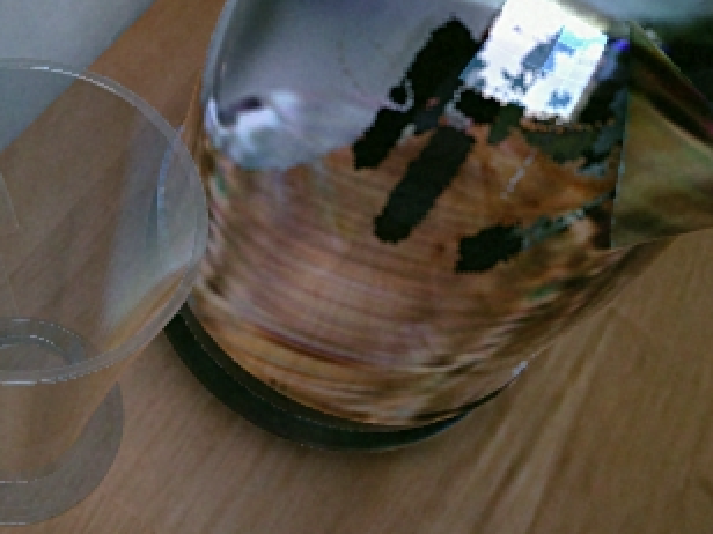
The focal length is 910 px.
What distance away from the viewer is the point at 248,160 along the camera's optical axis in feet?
0.764

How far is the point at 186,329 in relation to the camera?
318 millimetres

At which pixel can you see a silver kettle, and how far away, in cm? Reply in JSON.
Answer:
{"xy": [427, 102], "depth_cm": 19.2}

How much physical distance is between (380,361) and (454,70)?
0.104 meters

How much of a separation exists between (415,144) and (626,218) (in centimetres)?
4.8

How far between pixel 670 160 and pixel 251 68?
9.8 cm

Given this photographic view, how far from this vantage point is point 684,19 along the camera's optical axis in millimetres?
179

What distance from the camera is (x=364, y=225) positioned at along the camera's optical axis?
0.218m

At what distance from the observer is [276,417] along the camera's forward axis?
1.042 feet

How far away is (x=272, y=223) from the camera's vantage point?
237mm

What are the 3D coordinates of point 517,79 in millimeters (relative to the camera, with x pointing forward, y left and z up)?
(183, -31, 37)

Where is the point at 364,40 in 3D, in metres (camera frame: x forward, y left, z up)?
(0.193, -0.002, 0.048)

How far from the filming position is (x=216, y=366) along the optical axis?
1.035 ft

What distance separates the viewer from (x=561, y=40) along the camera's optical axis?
0.585 feet

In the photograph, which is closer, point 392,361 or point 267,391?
point 392,361

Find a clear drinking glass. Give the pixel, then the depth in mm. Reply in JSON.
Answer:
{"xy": [17, 364], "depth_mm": 277}

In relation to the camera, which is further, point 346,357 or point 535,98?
point 346,357

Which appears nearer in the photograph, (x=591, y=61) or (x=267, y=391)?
(x=591, y=61)
